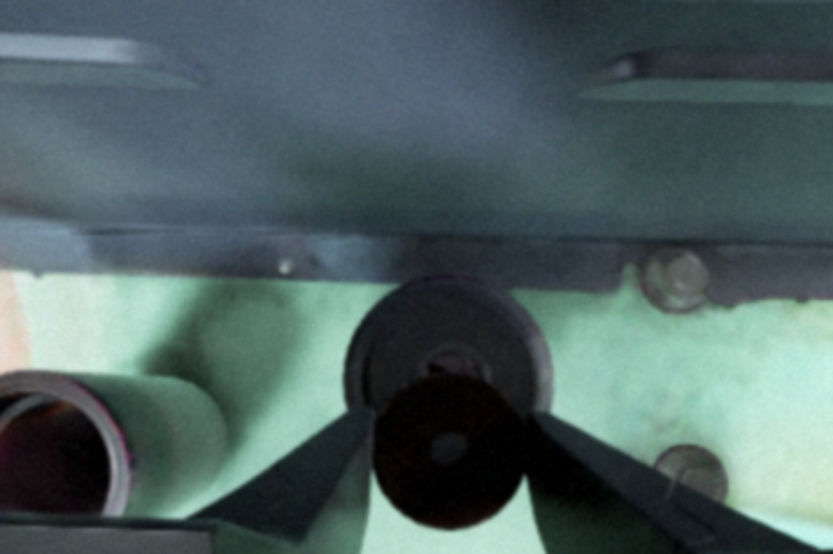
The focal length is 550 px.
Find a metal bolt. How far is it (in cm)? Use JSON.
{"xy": [666, 282], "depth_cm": 22.1}
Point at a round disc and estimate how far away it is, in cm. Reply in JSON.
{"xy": [410, 469], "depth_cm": 10.7}
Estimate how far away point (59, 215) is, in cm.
21.6
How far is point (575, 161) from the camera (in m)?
0.161
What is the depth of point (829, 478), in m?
0.225
